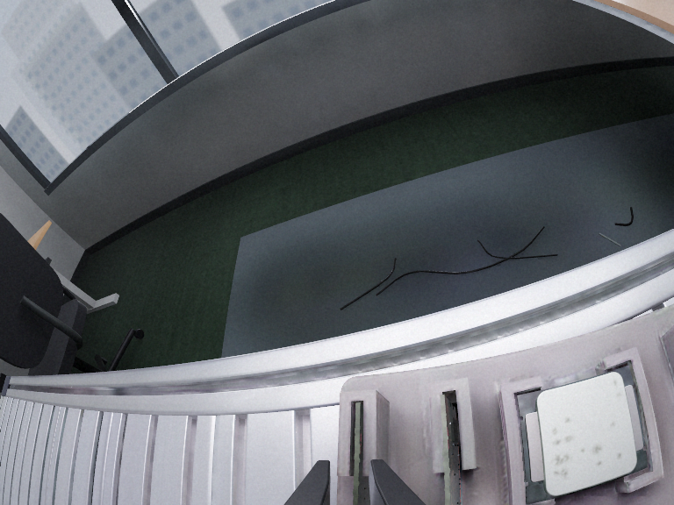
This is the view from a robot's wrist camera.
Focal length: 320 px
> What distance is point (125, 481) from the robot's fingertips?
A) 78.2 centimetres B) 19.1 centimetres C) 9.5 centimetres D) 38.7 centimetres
B
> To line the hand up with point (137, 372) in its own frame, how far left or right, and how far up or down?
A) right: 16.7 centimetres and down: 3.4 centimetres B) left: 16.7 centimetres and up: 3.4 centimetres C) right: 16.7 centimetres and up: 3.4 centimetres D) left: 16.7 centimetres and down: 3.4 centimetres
D
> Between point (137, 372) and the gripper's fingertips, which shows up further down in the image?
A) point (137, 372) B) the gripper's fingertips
B
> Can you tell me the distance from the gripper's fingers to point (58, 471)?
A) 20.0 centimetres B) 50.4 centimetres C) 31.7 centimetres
C
